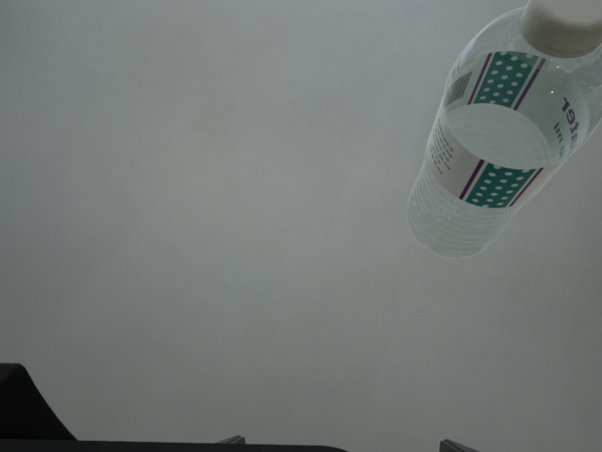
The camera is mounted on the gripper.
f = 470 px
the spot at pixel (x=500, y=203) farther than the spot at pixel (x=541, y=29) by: 7.4 centimeters
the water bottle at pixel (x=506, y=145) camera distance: 18.7 centimeters
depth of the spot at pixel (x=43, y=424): 5.8 centimeters
